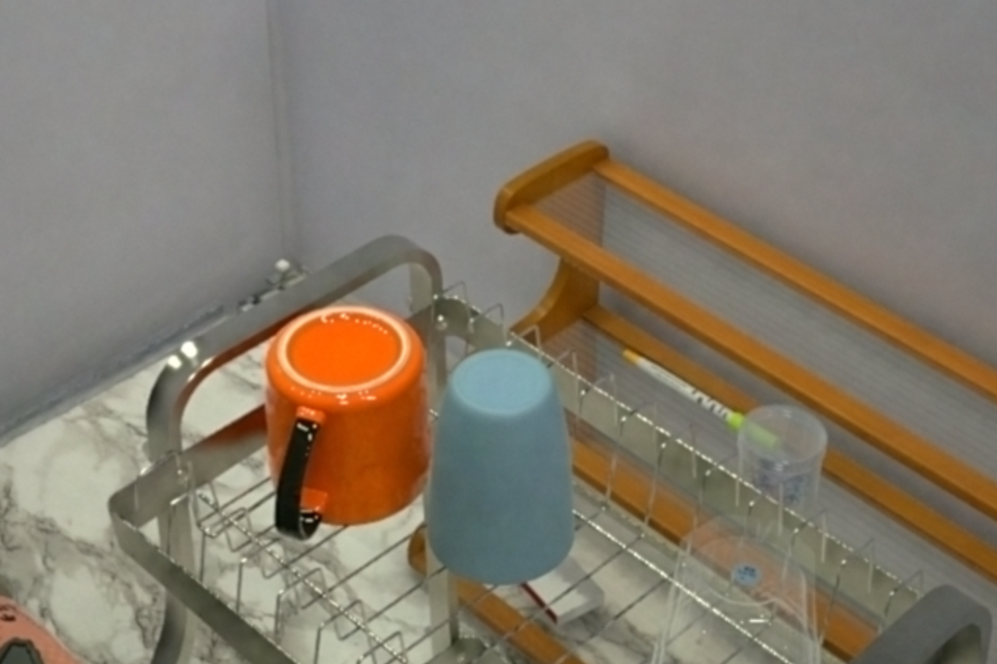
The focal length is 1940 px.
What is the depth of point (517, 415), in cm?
94.7
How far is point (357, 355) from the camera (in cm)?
101.7
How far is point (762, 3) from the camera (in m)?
1.246
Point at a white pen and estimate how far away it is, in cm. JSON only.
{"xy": [686, 393], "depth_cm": 138.8}
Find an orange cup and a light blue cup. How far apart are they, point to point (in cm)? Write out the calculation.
Orange cup: at (339, 432), depth ≈ 99.3 cm
Light blue cup: at (522, 512), depth ≈ 97.0 cm
Offset in the image plane ≈ 10.0 cm
Depth offset = 99.3 - 97.0 = 2.3 cm
Straight-line distance = √(offset in the image plane² + depth offset²) = √(10.0² + 2.3²) = 10.3 cm
